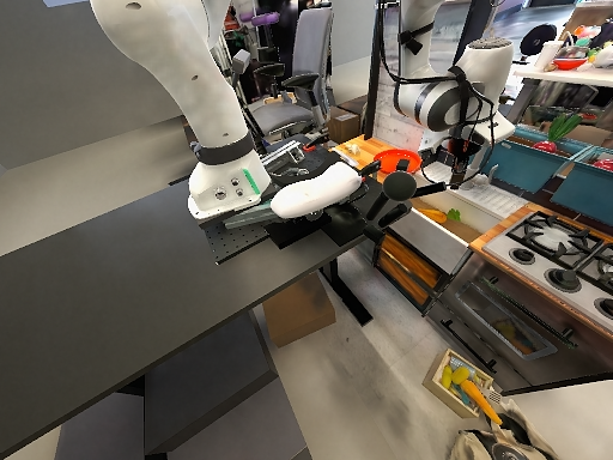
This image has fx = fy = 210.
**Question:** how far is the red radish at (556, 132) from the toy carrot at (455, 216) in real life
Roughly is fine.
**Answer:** 12 inches

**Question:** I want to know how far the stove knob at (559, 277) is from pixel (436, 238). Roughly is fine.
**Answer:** 11 inches

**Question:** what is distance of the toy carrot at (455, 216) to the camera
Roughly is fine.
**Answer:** 28 inches

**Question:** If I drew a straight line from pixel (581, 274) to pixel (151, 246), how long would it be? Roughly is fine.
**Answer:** 41 inches

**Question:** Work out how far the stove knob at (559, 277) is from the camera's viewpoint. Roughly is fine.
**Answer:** 18 inches

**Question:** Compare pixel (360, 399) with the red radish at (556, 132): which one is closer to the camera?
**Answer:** the red radish at (556, 132)

